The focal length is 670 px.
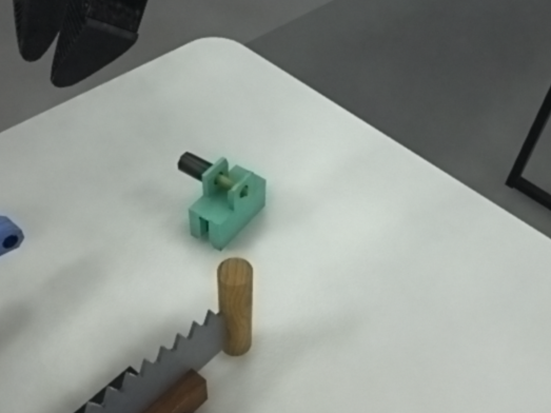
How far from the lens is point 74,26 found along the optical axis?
0.35 metres

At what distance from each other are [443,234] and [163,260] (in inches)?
9.17

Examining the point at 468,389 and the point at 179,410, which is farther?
the point at 468,389

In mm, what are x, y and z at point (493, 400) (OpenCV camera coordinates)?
(156, 140, 461)

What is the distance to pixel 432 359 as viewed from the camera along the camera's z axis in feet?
1.58

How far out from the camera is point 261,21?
219.3 cm

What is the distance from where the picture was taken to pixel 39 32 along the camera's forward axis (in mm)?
412

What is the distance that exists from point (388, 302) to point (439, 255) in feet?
0.23

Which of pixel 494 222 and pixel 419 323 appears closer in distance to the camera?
pixel 419 323

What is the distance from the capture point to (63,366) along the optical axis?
0.47 m

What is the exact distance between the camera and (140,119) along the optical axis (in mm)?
651

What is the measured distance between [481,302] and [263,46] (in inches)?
66.59

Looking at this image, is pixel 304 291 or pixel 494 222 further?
pixel 494 222

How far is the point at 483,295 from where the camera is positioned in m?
0.52

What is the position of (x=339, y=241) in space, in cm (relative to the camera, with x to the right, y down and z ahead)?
(5.4, 3.0, 55.8)

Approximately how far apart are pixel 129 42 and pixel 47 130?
30.2 centimetres

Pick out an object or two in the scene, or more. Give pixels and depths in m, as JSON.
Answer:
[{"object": "teal block", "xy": [217, 207], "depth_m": 0.535}]

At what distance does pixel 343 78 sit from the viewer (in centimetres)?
202.0
